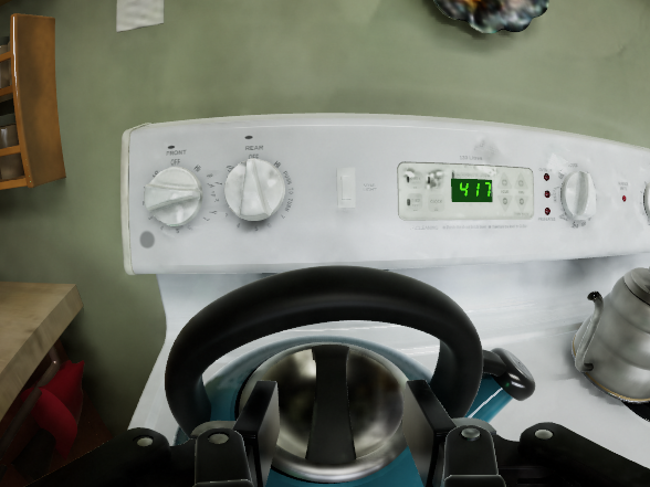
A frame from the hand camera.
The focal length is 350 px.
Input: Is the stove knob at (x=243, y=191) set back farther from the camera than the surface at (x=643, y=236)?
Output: No
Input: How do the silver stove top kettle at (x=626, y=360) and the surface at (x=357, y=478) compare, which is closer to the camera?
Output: The surface at (x=357, y=478)
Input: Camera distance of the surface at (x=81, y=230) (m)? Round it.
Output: 0.45 metres
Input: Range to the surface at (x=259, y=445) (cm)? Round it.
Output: 8 centimetres
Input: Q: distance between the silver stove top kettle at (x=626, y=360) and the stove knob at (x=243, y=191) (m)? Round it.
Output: 0.40 metres
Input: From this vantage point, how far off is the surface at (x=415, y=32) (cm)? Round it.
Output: 38 centimetres
